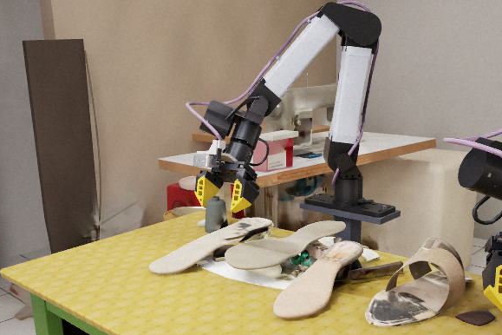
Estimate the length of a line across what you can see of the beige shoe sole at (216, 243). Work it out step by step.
Physical size ≈ 24.7 cm
Edges: (149, 269), (273, 222)
Size in the image = sqrt((273 - 149)^2 + (269 - 222)^2) = 133 px
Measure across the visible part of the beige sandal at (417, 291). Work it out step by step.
Physical size ≈ 8.1 cm
Edges: (396, 271), (440, 313)
Size in the image = sqrt((440 - 396)^2 + (313 - 271)^2) = 61 px
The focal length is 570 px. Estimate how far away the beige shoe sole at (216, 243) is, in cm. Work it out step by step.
Depth = focal length * physical size / size in the image = 570 * 24.7 / 133 = 105.9 cm
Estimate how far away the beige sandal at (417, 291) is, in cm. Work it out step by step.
Depth = focal length * physical size / size in the image = 570 * 8.1 / 61 = 75.7 cm
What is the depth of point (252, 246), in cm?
95.7
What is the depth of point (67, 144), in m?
2.495
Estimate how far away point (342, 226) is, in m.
1.016
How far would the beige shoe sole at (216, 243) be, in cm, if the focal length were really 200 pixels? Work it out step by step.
Depth = focal length * physical size / size in the image = 200 * 24.7 / 133 = 37.1 cm
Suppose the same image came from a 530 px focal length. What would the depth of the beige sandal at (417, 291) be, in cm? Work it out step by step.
Depth = focal length * physical size / size in the image = 530 * 8.1 / 61 = 70.4 cm
